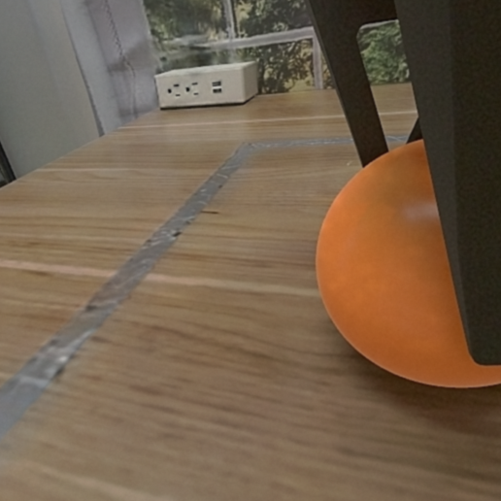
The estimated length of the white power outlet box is 15.2 centimeters.
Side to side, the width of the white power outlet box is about 6.3 centimeters.
